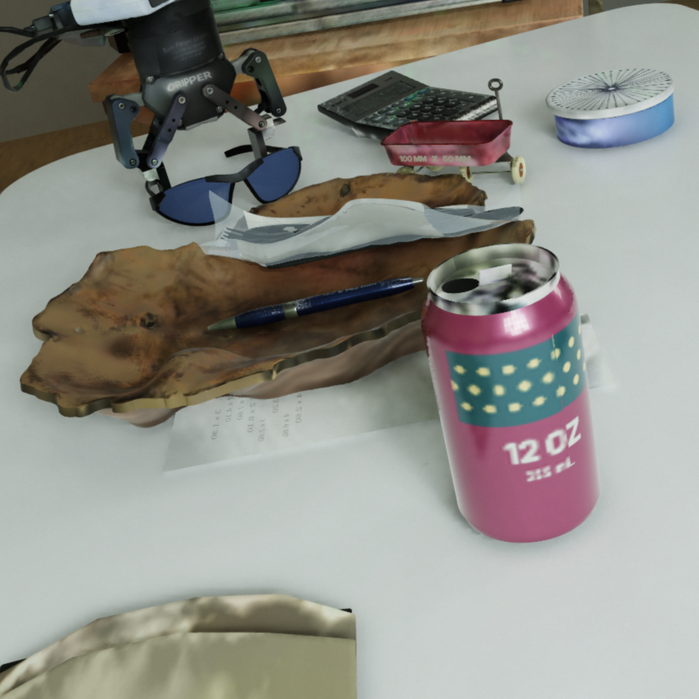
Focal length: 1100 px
- I'd like the distance from the camera to the red toy wagon at column 467, row 136. Answer in centimeters. Tell me briefly.
- Estimated at 88.0 centimeters.
- Ranking pixel column 635, row 66 and the long grey plastic packaging at column 247, row 245 by distance from the camera, which comes out farther? Tell me briefly.
- I think pixel column 635, row 66.
- Check if the blue pen at column 291, row 311 is closer to camera than the pink soda can at column 501, row 362. Yes or no?
- No.
